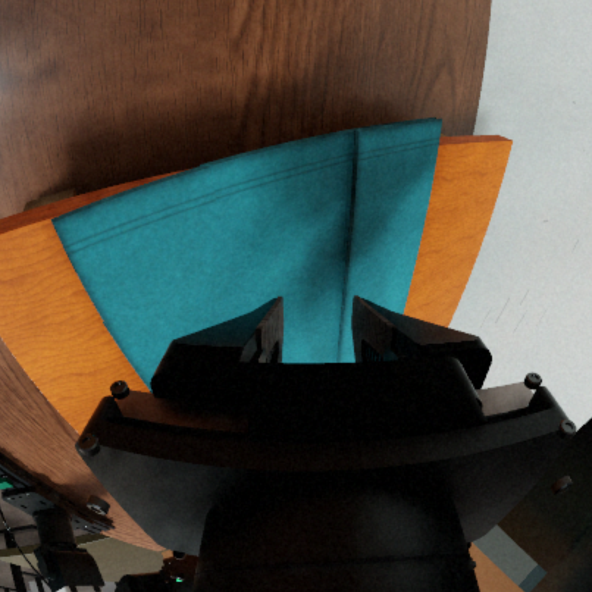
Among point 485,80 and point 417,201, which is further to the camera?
point 485,80

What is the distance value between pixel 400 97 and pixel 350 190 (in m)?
0.178

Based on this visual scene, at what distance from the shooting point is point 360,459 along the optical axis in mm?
51

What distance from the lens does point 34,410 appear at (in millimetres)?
285

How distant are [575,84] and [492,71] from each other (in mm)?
118

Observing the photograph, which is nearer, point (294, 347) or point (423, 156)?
point (423, 156)

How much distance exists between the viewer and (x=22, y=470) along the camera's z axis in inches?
12.63

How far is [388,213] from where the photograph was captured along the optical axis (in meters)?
0.226

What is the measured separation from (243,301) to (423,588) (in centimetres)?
18.8

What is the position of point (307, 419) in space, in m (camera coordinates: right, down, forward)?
(0.002, 0.022, 0.057)

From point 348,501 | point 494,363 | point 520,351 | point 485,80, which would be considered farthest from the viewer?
point 494,363

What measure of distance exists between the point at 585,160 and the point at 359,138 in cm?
32.4

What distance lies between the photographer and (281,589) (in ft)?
0.117

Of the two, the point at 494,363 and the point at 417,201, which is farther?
the point at 494,363

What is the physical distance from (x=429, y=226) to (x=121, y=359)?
0.270 meters

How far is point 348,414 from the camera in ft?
0.189

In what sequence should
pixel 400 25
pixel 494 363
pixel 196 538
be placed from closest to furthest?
pixel 196 538 → pixel 400 25 → pixel 494 363

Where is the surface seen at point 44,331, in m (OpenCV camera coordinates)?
(-0.140, 0.025, 0.152)

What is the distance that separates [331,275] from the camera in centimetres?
24.0

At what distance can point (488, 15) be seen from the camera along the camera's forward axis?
26.7cm

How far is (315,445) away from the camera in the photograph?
0.177 feet

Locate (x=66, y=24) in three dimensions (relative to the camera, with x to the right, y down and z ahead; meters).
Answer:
(-0.147, -0.160, 0.122)

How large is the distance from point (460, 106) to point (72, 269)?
44.2 centimetres
